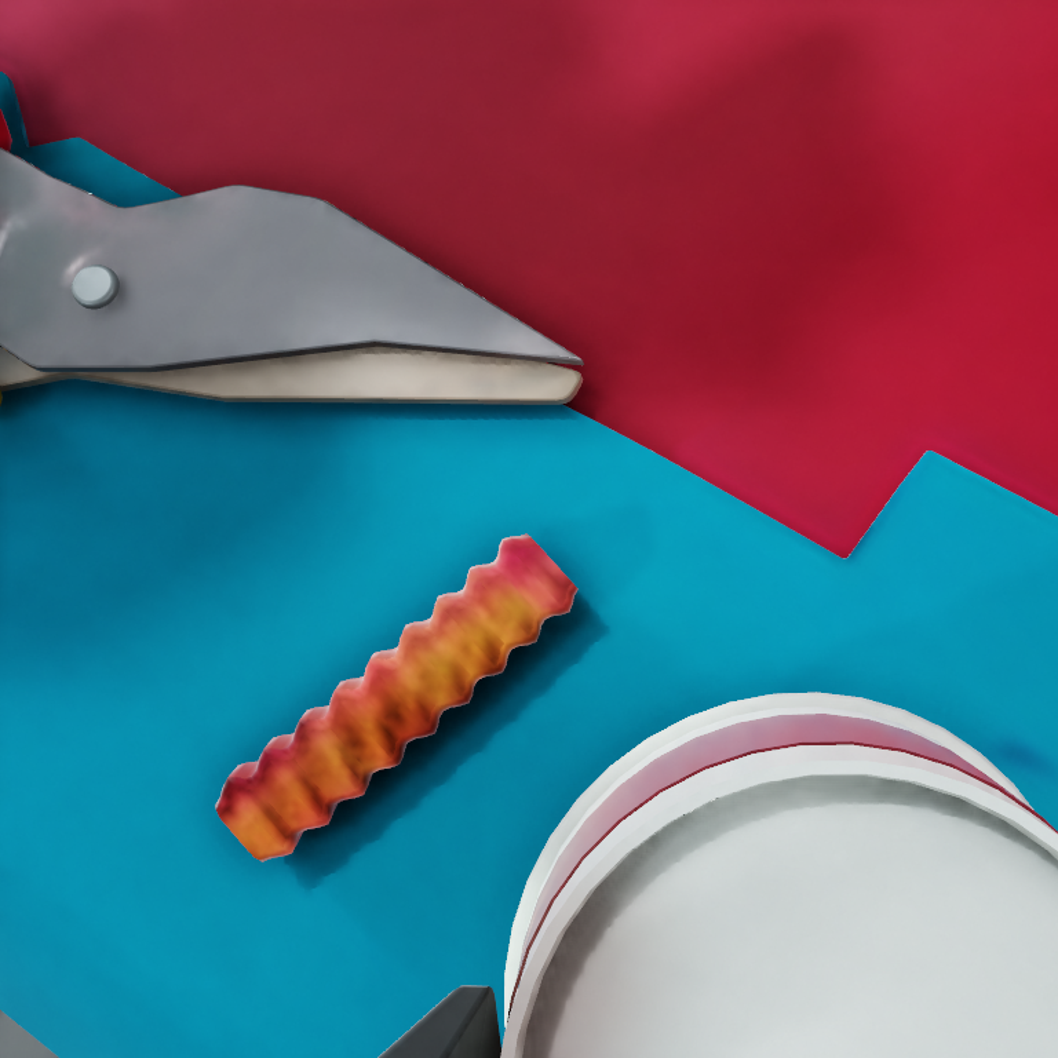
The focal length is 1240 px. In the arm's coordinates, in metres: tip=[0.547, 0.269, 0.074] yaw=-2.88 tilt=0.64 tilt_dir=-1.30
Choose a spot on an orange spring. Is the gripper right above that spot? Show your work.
Orange spring: at (364, 732)
Where the gripper would land: (816, 962)
Error right in the picture ~ -0.068 m
Error up in the picture ~ 0.033 m
Picture right, in the arm's axes = (cos(yaw), sin(yaw)) = (cos(-2.88), sin(-2.88)) = (-0.966, -0.259)
Picture up, in the arm's axes = (-sin(yaw), cos(yaw)) = (0.259, -0.966)
Move = error right * picture right + error up * picture up = -0.068 * (-0.966, -0.259) + 0.033 * (0.259, -0.966) = (0.074, -0.014) m
Target = tip + move = (0.547, 0.269) + (0.074, -0.014) = (0.621, 0.255) m
Length of the move = sqrt(0.074**2 + (-0.014)**2) = 0.075 m
Lined up (within 0.02 m)? 0.075 >= 0.02, so no
